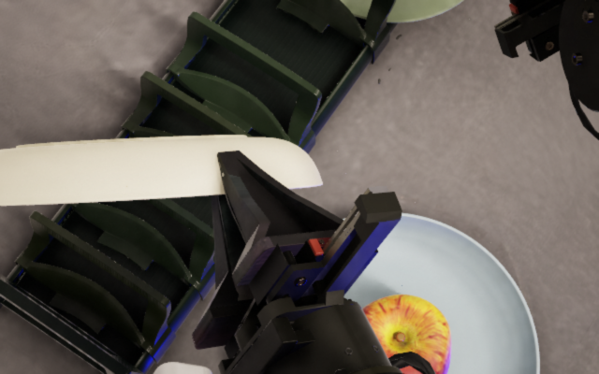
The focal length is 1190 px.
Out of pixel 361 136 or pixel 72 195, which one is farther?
pixel 361 136

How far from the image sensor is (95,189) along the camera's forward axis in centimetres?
52.7

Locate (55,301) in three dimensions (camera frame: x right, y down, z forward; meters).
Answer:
(-0.161, 0.076, 0.785)

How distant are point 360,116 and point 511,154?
11.2 cm

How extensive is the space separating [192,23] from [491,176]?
239mm

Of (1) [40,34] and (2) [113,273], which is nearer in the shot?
(2) [113,273]

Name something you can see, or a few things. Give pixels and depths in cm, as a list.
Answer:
- cream plate [79, 182]: 52.9 cm

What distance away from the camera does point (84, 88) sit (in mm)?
848

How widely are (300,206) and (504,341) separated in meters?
0.324

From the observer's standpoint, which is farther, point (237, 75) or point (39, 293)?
point (237, 75)

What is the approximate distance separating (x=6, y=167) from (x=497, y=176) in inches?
16.19

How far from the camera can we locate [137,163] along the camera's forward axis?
1.748ft

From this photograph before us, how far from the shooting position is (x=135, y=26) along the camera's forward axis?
0.866 m

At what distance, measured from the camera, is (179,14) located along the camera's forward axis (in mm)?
872

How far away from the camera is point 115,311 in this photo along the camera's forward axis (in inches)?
30.57

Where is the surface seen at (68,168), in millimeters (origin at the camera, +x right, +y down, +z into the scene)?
(-103, -8, 533)

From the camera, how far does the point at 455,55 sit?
34.58 inches

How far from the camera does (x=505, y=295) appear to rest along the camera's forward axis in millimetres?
808
